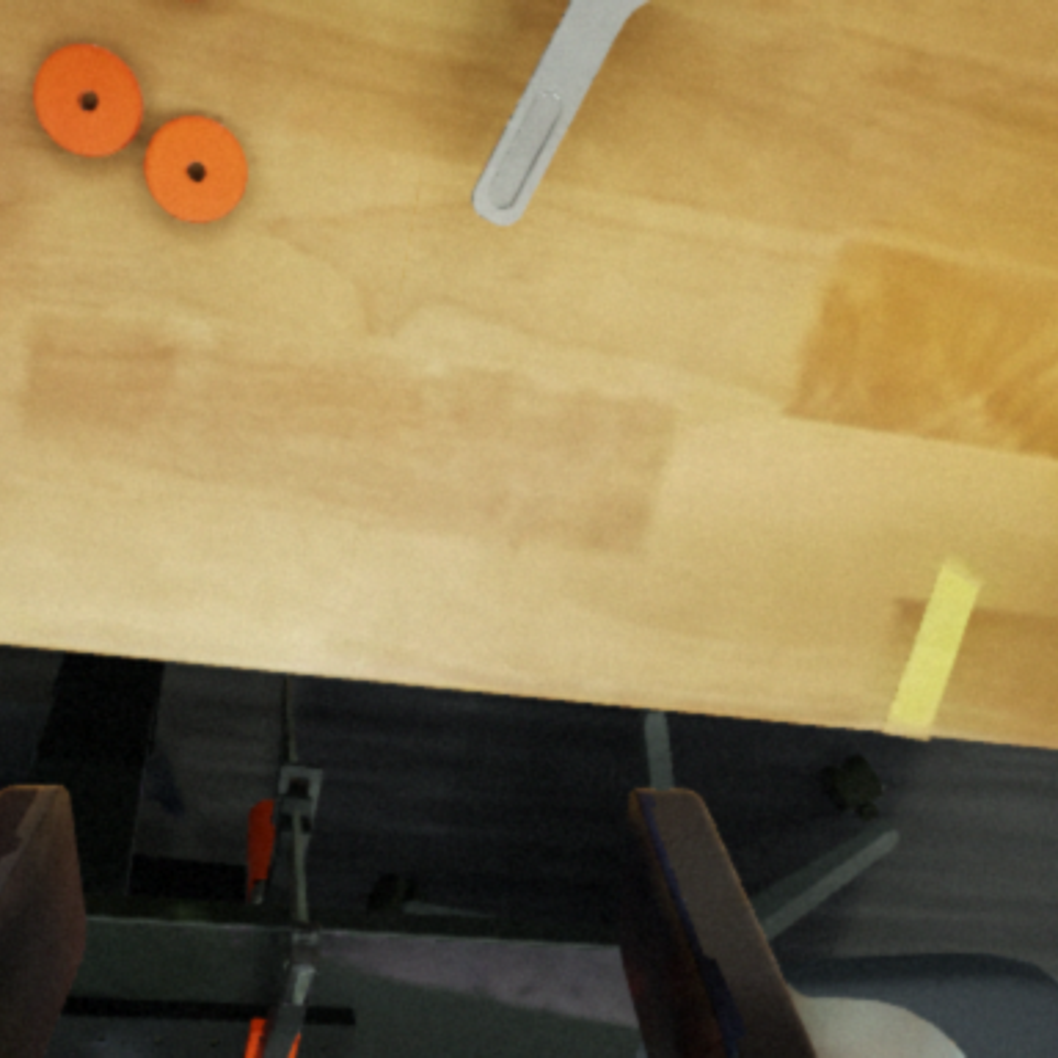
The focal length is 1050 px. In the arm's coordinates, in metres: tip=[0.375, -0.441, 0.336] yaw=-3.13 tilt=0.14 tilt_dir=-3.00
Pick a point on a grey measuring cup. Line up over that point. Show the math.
Grey measuring cup: at (505, 169)
Where the gripper would land: (280, 355)
Error right in the image ~ 0.078 m
Error up in the image ~ 0.071 m
Image right, in the arm's axes = (cos(yaw), sin(yaw)) = (cos(-3.13), sin(-3.13)) = (-1.000, -0.012)
Image up, in the arm's axes = (-sin(yaw), cos(yaw)) = (0.012, -1.000)
Move = error right * image right + error up * image up = 0.078 * (-1.000, -0.012) + 0.071 * (0.012, -1.000) = (-0.077, -0.072) m
Target = tip + move = (0.375, -0.441) + (-0.077, -0.072) = (0.298, -0.513) m
Length of the move = sqrt((-0.077)**2 + (-0.072)**2) = 0.105 m
Lined up already (within 0.02 m)? 0.105 >= 0.02, so no
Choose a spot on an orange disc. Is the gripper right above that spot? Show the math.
Orange disc: at (114, 81)
Where the gripper would land: (280, 355)
Error right in the image ~ -0.055 m
Error up in the image ~ 0.101 m
Image right, in the arm's axes = (cos(yaw), sin(yaw)) = (cos(-3.13), sin(-3.13)) = (-1.000, -0.012)
Image up, in the arm's axes = (-sin(yaw), cos(yaw)) = (0.012, -1.000)
Move = error right * image right + error up * image up = -0.055 * (-1.000, -0.012) + 0.101 * (0.012, -1.000) = (0.056, -0.100) m
Target = tip + move = (0.375, -0.441) + (0.056, -0.100) = (0.431, -0.541) m
Length of the move = sqrt(0.056**2 + (-0.100)**2) = 0.115 m
Lined up (within 0.02 m)? 0.115 >= 0.02, so no
